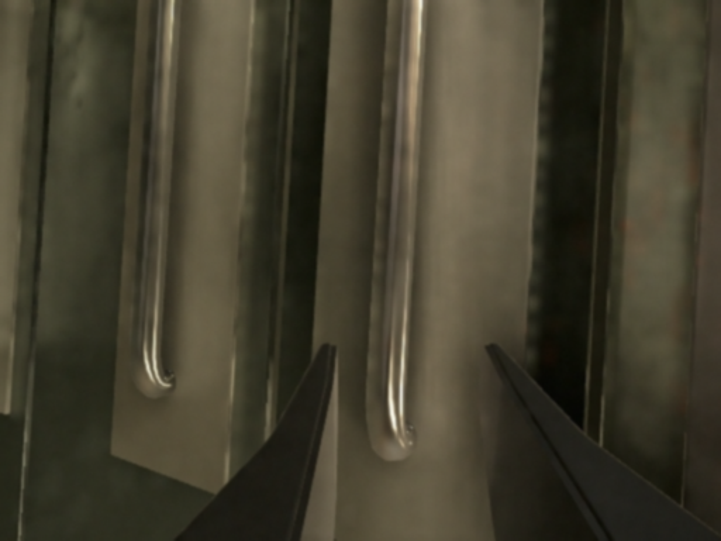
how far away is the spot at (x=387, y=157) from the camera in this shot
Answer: Close to 11.4 centimetres.
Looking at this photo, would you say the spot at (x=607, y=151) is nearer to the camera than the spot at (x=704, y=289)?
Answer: No
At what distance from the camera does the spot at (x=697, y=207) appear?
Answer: Maybe 8.6 centimetres.
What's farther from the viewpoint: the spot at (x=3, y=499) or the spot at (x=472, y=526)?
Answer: It would be the spot at (x=3, y=499).
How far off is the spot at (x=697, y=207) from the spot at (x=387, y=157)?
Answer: The distance is about 5.9 centimetres.
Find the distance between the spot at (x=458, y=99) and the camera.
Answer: 12.1 centimetres or so.
